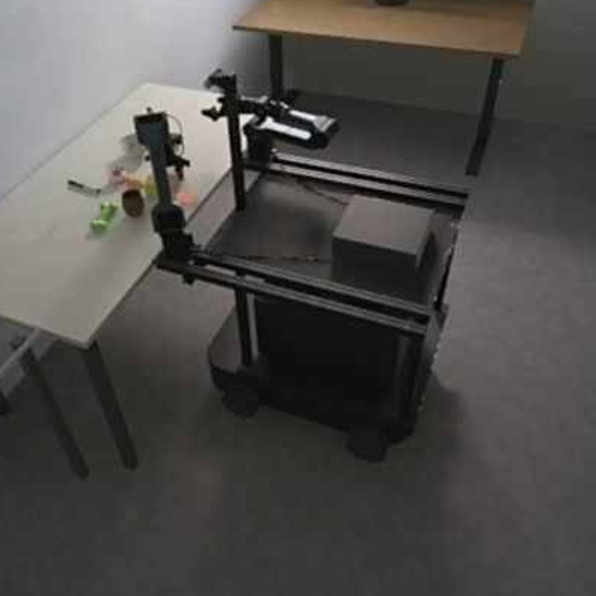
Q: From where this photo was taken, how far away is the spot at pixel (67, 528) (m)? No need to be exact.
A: 2.0 m
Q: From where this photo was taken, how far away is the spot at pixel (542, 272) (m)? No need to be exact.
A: 2.9 m
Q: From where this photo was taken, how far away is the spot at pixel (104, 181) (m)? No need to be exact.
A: 2.2 m
